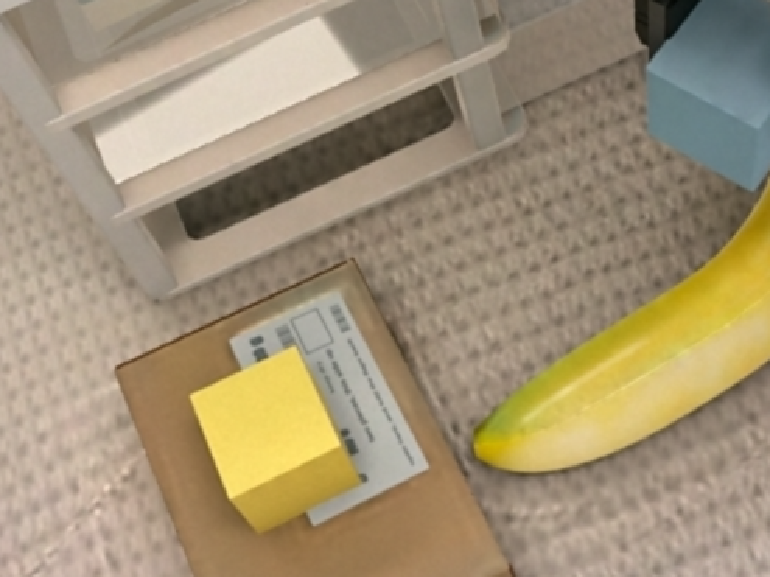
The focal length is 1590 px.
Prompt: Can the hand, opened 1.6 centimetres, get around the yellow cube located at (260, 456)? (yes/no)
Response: No.

